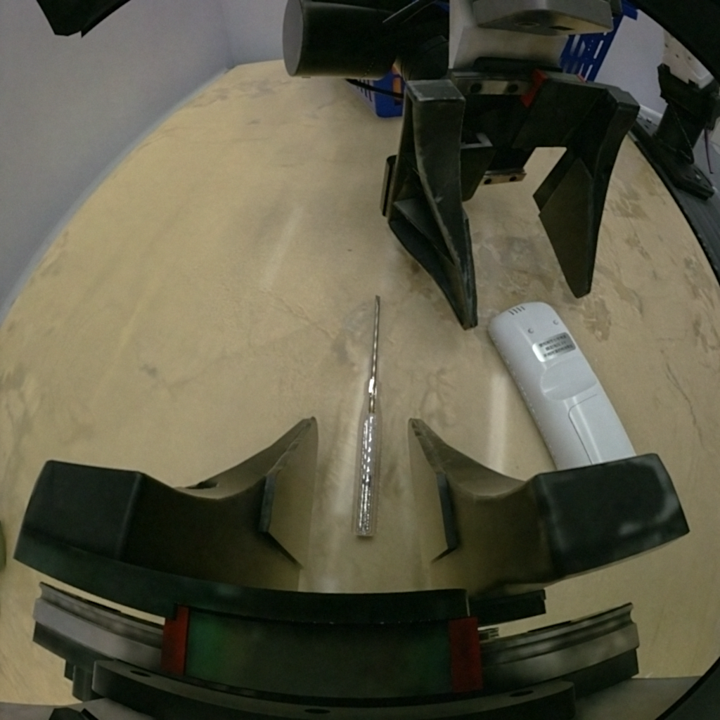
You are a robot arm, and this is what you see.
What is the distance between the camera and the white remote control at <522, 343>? 18cm.
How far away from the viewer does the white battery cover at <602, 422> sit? 15cm.
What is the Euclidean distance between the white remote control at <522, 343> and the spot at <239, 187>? 27cm.
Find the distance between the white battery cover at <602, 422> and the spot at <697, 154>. 67cm.
